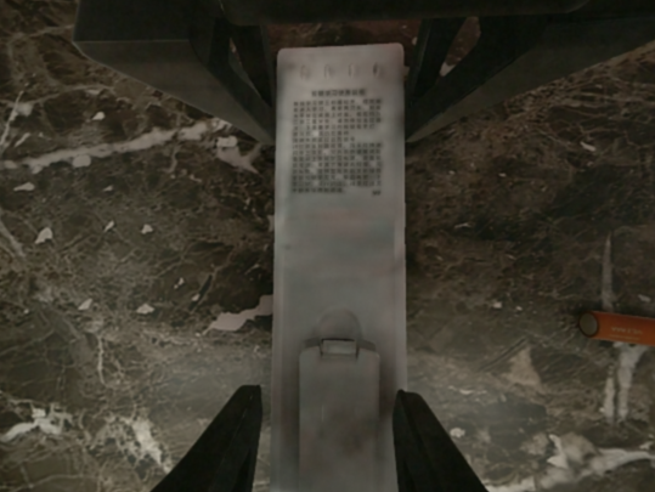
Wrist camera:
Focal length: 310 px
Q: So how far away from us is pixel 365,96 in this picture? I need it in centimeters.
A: 11.0 centimetres.
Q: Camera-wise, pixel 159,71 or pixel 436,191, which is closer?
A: Pixel 159,71.
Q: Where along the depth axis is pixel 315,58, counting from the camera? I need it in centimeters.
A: 11.1 centimetres.
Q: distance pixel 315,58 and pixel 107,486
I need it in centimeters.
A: 19.0 centimetres.
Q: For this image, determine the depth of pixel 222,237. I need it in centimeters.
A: 12.8 centimetres.
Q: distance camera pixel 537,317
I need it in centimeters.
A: 13.2 centimetres.
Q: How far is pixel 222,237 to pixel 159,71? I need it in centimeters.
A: 8.0 centimetres.
